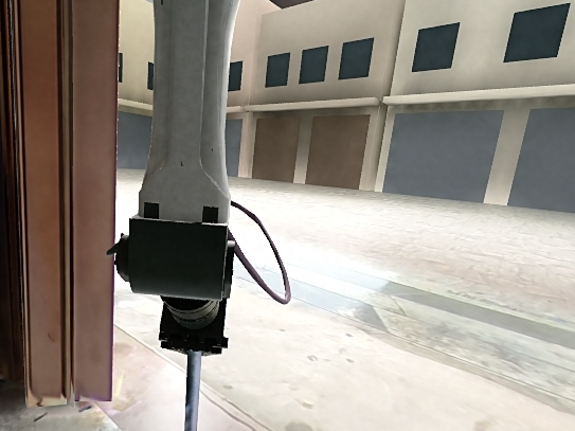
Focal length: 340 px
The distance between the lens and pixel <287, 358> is 1.066 m.
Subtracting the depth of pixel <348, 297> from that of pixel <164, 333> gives -1.734 m.
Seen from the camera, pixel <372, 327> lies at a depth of 1.668 m.
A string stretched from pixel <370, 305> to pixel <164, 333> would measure 1.779 m.
